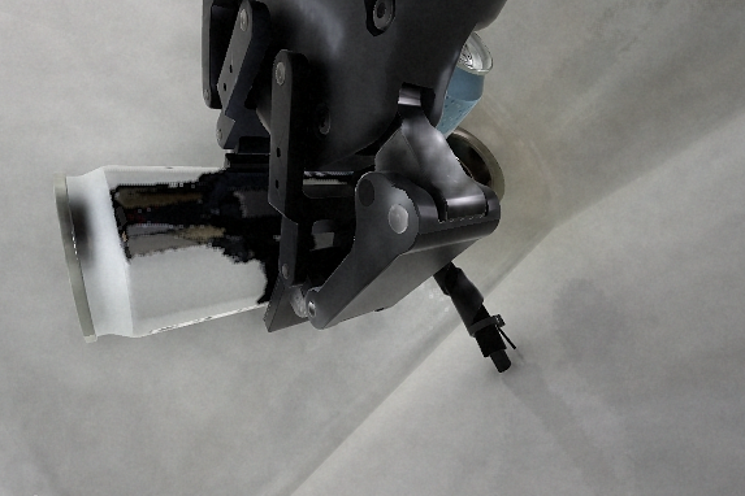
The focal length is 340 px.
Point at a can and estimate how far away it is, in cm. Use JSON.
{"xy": [204, 253], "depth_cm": 10.6}
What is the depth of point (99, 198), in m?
0.095
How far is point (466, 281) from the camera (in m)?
0.128
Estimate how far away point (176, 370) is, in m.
0.162
